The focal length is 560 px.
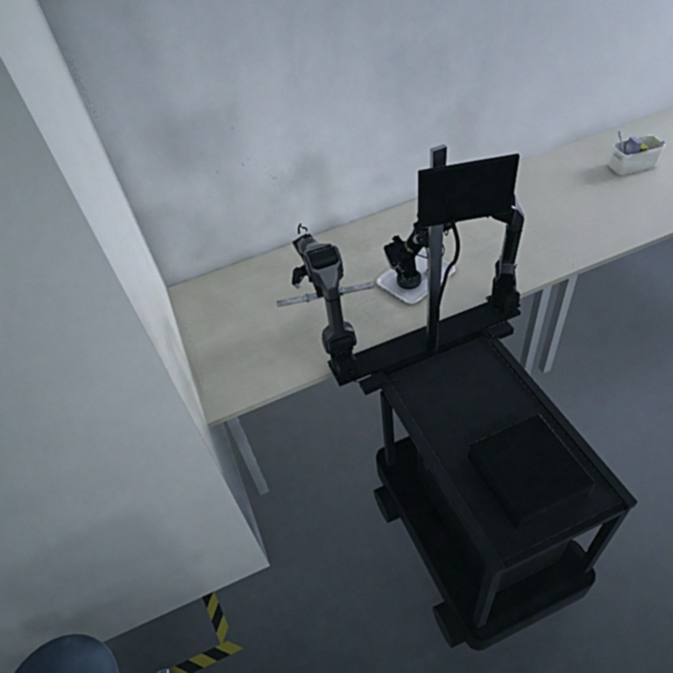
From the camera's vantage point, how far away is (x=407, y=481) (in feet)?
7.010

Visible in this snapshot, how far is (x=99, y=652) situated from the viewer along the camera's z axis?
1662 mm

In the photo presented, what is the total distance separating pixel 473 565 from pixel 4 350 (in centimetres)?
150.6

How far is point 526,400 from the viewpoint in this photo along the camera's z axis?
5.642 ft

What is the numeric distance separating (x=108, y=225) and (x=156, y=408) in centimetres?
44.5

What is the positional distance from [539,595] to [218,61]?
6.518 feet

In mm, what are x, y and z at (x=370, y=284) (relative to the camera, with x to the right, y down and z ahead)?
(114, -177, 1909)

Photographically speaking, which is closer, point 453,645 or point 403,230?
point 453,645

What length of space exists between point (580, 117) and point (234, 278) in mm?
1719

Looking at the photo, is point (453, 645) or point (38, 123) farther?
point (453, 645)

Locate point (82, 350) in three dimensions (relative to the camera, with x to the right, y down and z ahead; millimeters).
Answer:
(-526, 30, 1169)

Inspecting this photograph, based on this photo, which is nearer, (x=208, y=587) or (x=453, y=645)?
(x=453, y=645)

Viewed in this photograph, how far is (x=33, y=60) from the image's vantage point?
1.060 meters

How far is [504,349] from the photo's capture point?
184.7cm

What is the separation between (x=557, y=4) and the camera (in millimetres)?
2121

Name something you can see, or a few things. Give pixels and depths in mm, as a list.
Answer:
- caddy [640,163]: 2400 mm
- black cable [439,300]: 1656 mm

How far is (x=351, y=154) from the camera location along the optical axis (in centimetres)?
219.3

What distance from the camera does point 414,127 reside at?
7.304ft
